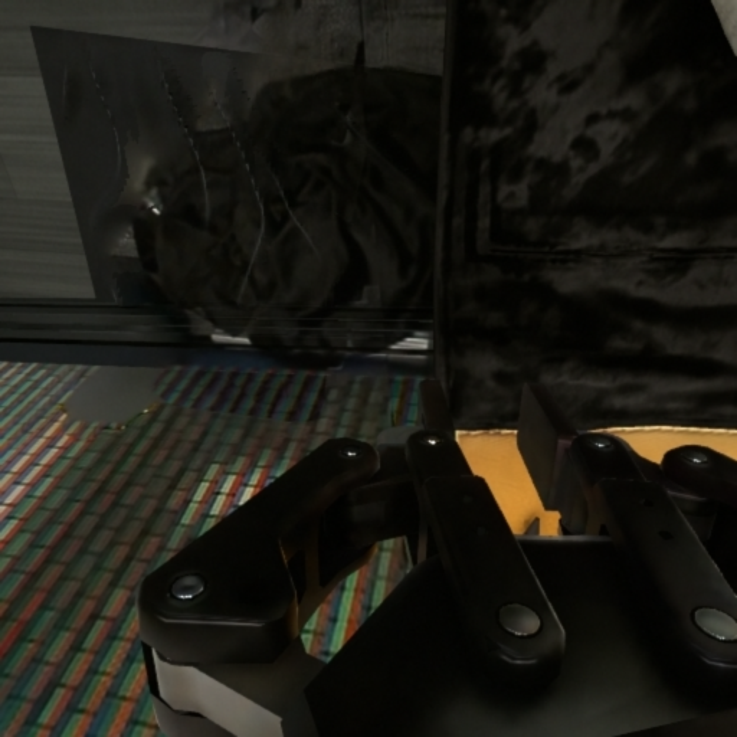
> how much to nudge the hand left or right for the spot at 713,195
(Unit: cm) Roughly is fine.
right 7 cm
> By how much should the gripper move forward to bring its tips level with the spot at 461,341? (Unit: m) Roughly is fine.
0.06 m
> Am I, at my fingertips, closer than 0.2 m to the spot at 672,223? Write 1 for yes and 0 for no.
1
